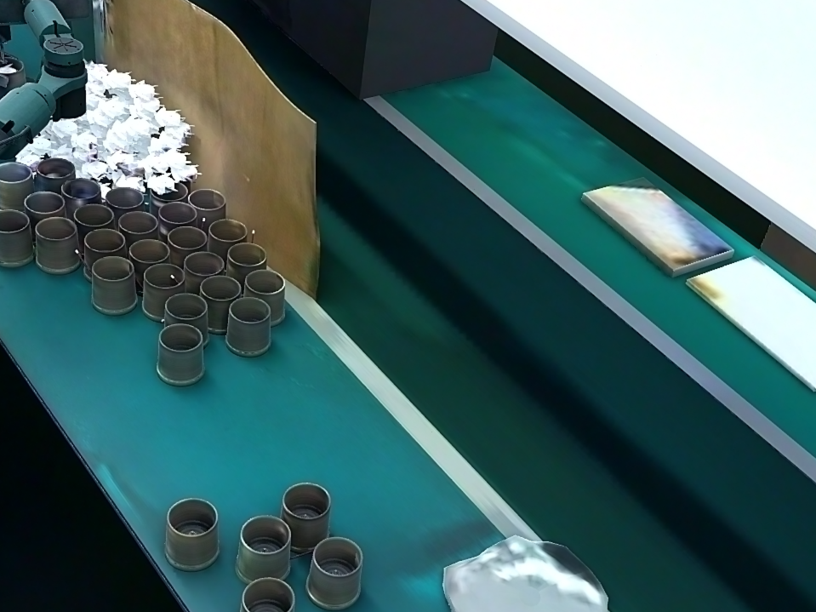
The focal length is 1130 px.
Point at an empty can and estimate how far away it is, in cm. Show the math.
Pixel: (51, 239)
Opposite edges: (58, 217), (58, 275)
Apparent size = 275 - 217 = 58 px
True size: about 8.6 cm
Distance = focal length * true size / apparent size = 1130 * 8.6 / 58 = 167.6 cm
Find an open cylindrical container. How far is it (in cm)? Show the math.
Pixel: (258, 538)
Opposite edges: (239, 578), (289, 527)
Apparent size = sqrt((289 - 239)^2 + (578 - 527)^2) = 71 px
True size: about 8.5 cm
Distance = focal length * true size / apparent size = 1130 * 8.5 / 71 = 135.3 cm
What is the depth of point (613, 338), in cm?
176.9
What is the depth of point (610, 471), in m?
1.552
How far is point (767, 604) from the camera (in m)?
1.425
